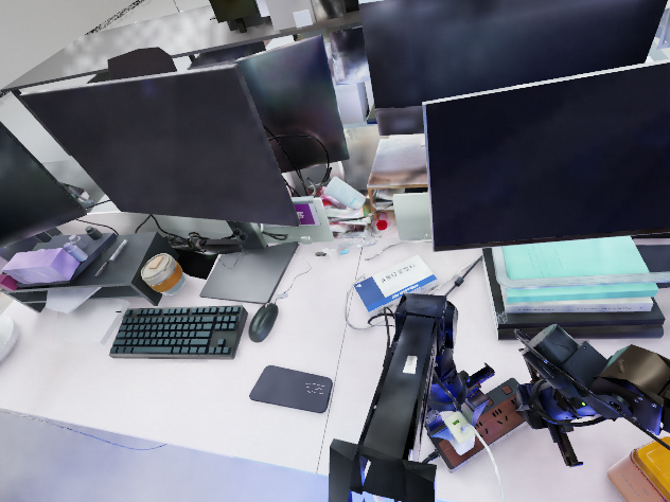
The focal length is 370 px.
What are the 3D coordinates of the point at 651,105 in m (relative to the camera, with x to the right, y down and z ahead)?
(0.411, -0.189, 0.481)

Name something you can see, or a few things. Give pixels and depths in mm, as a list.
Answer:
- dark rounded slab (314, 393): 771 mm
- black keyboard (172, 340): 925 mm
- yellow tin box (630, 476): 518 mm
- grey book (598, 304): 693 mm
- black monitor (501, 197): 614 mm

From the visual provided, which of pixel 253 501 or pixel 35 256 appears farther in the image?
pixel 253 501

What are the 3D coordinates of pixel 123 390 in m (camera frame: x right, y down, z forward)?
(-0.514, 0.339, 0.897)

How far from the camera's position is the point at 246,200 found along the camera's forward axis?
75.6 cm

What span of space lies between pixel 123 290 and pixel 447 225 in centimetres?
90.4

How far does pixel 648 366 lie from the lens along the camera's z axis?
0.40 meters

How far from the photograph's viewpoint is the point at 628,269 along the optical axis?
696 millimetres

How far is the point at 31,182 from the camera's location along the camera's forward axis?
918 millimetres

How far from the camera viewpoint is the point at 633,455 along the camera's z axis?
49.4cm

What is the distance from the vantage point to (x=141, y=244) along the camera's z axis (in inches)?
42.05

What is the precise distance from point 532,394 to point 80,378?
1.04 meters

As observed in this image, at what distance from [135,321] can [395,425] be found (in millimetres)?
894

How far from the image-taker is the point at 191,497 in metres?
1.41

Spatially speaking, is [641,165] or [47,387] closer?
[641,165]

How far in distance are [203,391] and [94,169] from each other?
578 millimetres

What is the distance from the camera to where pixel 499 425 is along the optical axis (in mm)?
633

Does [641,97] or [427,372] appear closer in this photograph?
[427,372]
